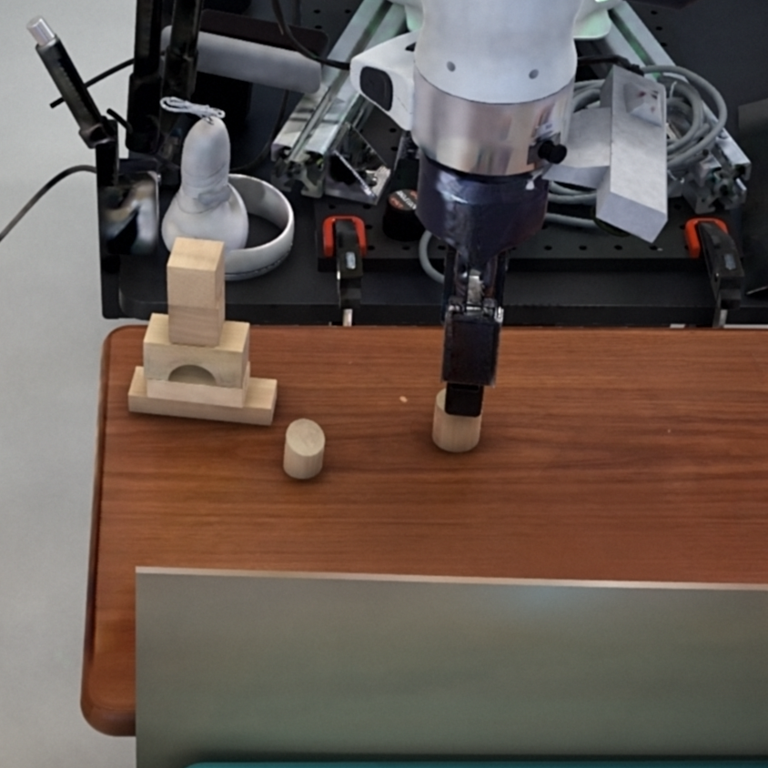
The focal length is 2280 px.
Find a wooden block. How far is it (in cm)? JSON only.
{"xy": [207, 277], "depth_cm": 134.7}
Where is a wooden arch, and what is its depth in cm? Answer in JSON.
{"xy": [233, 368], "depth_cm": 138.8}
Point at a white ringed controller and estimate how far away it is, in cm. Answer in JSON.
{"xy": [201, 194], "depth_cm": 157.6}
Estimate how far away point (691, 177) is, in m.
1.639
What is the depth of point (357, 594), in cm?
109.9
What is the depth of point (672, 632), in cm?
112.6
